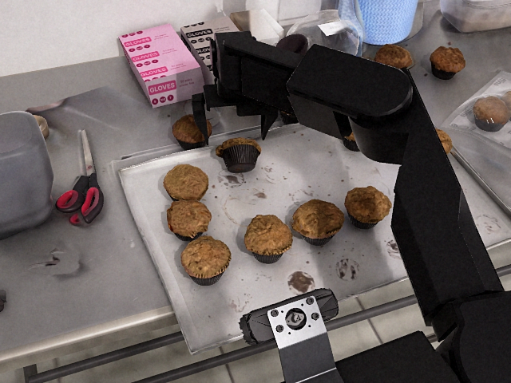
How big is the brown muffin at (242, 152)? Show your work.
True size ≈ 7.1 cm
Edge pixels: (225, 165), (256, 142)
Apparent size = √((256 - 225)² + (165 - 142)²) = 39 px
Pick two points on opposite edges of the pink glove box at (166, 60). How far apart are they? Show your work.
True size ≈ 12.3 cm
Edge pixels: (136, 77), (188, 49)
Apparent size = √((188 - 136)² + (77 - 49)²) = 59 px
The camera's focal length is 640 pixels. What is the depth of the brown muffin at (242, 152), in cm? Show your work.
Depth = focal length · true size / apparent size = 640 · 7.1 / 39 = 116.5 cm
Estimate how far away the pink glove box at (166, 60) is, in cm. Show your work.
Depth = focal length · true size / apparent size = 640 · 12.3 / 59 = 133.4 cm
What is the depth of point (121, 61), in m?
1.426
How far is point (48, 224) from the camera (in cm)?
109.8
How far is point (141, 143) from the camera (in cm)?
124.5
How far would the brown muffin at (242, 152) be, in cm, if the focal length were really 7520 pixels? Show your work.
Depth = focal length · true size / apparent size = 7520 · 7.1 / 39 = 1369.0 cm
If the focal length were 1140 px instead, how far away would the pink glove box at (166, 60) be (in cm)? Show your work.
Depth = focal length · true size / apparent size = 1140 · 12.3 / 59 = 237.7 cm
